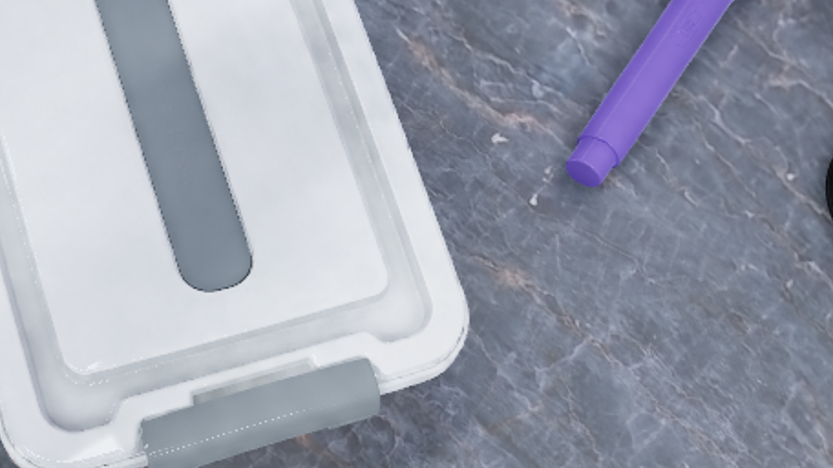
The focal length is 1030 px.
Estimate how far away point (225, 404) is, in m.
0.441
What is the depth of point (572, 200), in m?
0.674
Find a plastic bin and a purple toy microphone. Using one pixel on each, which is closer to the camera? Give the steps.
Plastic bin: at (216, 417), depth ≈ 43.9 cm
Purple toy microphone: at (638, 86), depth ≈ 66.6 cm
Compare the depths: 43.9 < 66.6
Closer to the camera: plastic bin
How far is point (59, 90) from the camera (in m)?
0.472
